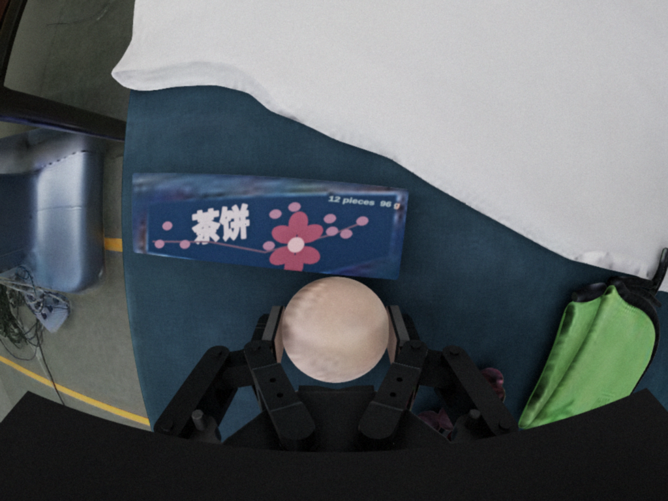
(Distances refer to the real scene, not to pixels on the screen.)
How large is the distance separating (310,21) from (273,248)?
0.150 m

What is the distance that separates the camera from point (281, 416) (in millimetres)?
97

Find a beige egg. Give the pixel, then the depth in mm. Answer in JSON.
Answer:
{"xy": [350, 327], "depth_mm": 158}

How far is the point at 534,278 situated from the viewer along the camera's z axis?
0.207 metres

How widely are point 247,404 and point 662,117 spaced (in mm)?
472

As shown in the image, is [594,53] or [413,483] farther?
[594,53]

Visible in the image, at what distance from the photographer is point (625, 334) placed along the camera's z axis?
0.622ft

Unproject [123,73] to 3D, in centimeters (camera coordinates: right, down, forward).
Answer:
(-15.0, -12.6, 16.8)

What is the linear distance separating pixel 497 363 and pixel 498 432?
0.148 metres

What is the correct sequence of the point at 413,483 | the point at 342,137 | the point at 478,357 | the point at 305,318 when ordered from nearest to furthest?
1. the point at 413,483
2. the point at 305,318
3. the point at 342,137
4. the point at 478,357

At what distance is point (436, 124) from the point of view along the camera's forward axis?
183 mm

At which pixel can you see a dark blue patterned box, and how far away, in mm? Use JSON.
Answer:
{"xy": [296, 237], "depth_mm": 165}

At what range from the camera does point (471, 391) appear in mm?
114

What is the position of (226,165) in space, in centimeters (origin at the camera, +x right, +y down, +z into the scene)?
(-6.9, -5.4, 19.1)

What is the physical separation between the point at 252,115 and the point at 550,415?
328 millimetres

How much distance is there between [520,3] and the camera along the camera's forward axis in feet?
0.540

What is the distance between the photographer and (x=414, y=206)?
197mm

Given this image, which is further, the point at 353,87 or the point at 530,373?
the point at 530,373

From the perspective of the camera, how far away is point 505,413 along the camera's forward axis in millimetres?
100
